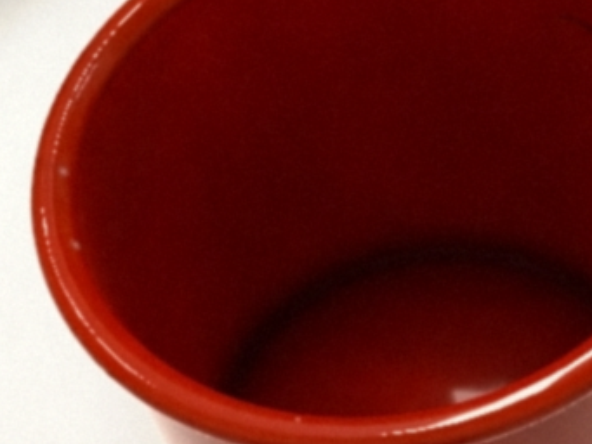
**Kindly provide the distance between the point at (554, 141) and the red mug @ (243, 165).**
48 mm

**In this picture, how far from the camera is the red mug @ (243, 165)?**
292 mm

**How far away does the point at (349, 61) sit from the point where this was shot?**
285 mm

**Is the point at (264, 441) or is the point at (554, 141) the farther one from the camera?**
The point at (554, 141)

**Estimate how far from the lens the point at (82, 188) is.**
248 mm

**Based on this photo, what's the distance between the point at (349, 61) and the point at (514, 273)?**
55 mm

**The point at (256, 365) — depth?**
315 mm

